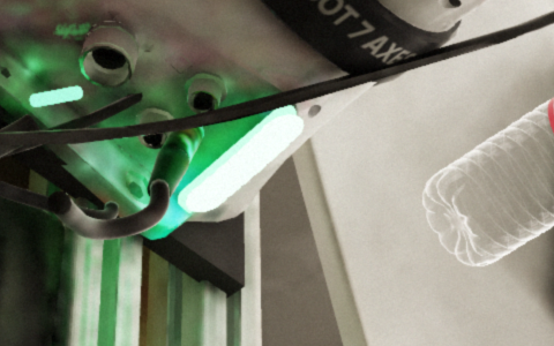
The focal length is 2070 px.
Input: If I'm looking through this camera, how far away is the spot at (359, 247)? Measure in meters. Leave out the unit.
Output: 1.132
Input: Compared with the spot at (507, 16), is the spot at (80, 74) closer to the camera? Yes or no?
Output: Yes
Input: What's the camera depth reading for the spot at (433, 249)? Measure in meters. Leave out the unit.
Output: 1.197
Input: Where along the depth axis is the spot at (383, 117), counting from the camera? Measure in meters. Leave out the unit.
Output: 1.240
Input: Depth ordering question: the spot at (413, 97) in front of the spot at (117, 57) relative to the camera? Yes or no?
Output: No
